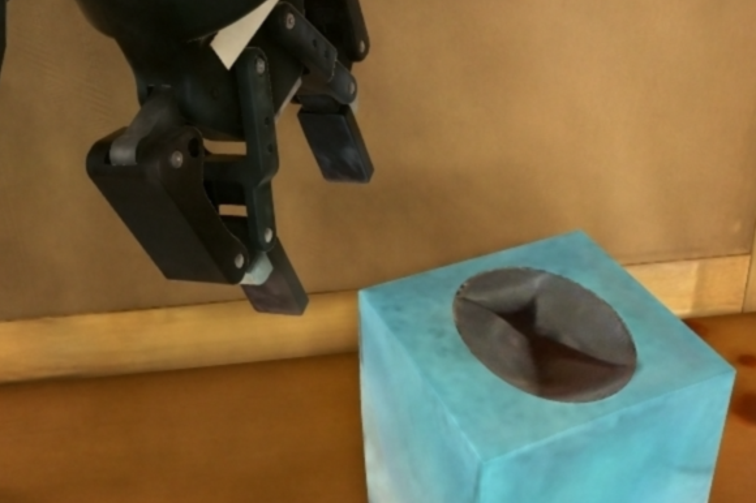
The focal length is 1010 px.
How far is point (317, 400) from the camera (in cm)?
55.6
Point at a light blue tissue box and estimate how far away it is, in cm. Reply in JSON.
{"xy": [533, 482], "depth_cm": 36.5}
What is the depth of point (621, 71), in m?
0.53
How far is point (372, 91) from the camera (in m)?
0.52
